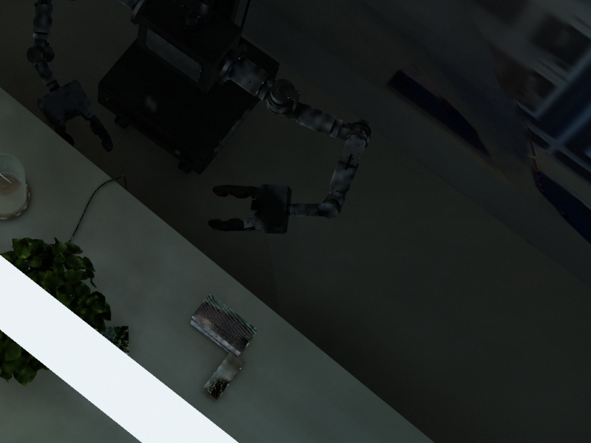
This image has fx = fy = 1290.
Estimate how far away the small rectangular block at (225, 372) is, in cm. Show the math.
True size ≈ 16.4 cm
Opposite edges: (208, 395), (238, 356)
Size in pixels = √((238 − 208)² + (395 − 356)²) = 49 px
Depth = focal length × true size / size in pixels = 1290 × 16.4 / 49 = 431.8 cm
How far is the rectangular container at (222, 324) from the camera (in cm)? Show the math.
True size ≈ 20.3 cm
Opposite edges: (198, 307), (248, 344)
Size in pixels = √((248 − 198)² + (344 − 307)²) = 62 px
Depth = focal length × true size / size in pixels = 1290 × 20.3 / 62 = 422.4 cm
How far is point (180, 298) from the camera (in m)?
4.44
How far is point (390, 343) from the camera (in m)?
5.23
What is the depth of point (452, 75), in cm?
480.0
